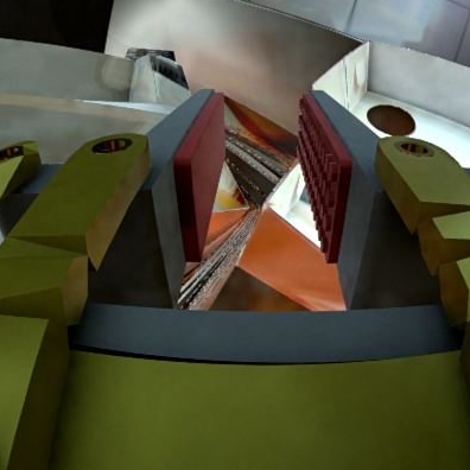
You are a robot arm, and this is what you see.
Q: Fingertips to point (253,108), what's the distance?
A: 220 mm
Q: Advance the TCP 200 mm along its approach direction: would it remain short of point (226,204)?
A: No
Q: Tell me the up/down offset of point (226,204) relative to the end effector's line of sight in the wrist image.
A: Down: 85 mm
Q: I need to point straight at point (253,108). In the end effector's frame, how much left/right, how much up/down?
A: Left: 6 mm, then down: 47 mm
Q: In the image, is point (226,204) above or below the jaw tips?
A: Below
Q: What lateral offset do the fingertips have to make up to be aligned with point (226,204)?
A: Left: 23 mm
